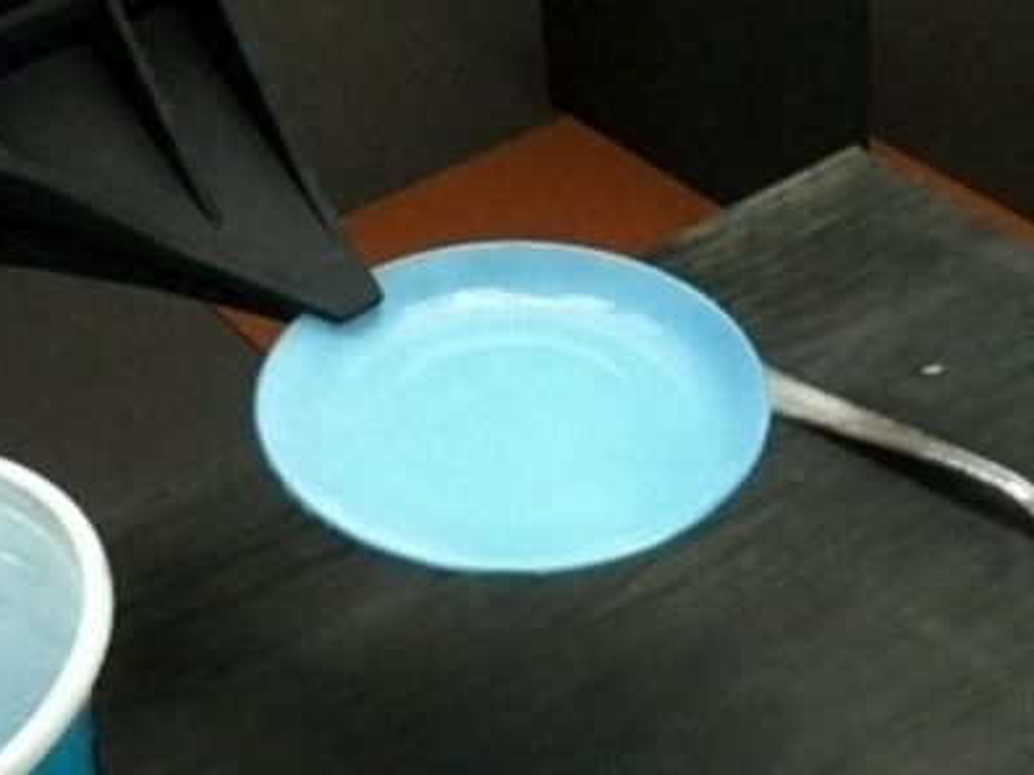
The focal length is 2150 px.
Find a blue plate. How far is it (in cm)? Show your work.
Pixel: (448, 407)
Opposite edges: (253, 408), (769, 408)
Apparent size = 769 - 253 = 516 px
True size: about 9.9 cm
Depth = focal length * true size / apparent size = 2150 * 9.9 / 516 = 41.2 cm
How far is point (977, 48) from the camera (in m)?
2.172
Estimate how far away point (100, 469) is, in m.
1.760
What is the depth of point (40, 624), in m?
0.354
